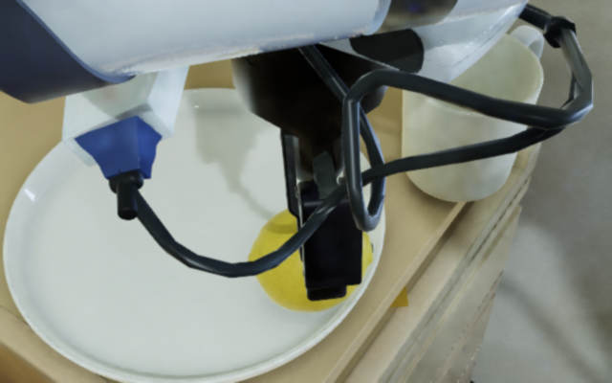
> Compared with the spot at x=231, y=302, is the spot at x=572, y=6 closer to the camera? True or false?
False
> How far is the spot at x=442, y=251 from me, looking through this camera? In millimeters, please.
From the viewpoint of this photo, the spot at x=442, y=251 is 602 millimetres away.
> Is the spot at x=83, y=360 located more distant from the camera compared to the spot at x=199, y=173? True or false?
False
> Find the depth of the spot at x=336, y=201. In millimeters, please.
The camera's distance to the spot at x=336, y=201 comes out to 296 millimetres.
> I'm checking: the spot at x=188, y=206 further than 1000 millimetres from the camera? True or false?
False
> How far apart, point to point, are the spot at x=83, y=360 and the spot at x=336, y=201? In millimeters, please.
The spot at x=83, y=360 and the spot at x=336, y=201 sit about 259 millimetres from each other.
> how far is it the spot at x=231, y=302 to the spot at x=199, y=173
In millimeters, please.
Going straight from the spot at x=231, y=302 to the spot at x=199, y=173 covers 120 millimetres.
